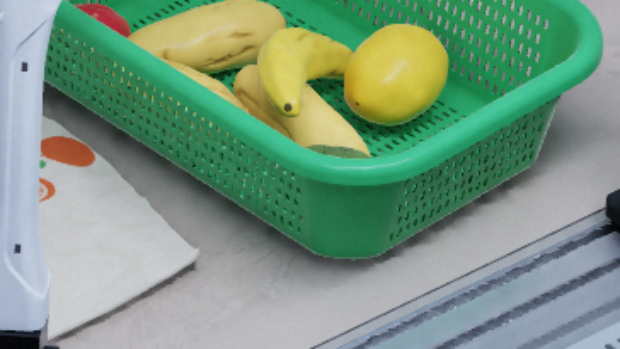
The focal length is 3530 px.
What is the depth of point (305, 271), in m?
2.22
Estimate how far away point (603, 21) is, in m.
2.47
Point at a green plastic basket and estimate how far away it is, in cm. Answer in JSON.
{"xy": [331, 203], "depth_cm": 217.9}
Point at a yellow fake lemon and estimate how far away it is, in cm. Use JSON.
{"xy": [409, 82], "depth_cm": 231.0}
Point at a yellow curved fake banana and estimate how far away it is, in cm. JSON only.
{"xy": [293, 65], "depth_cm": 226.0}
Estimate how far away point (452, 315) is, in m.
2.19
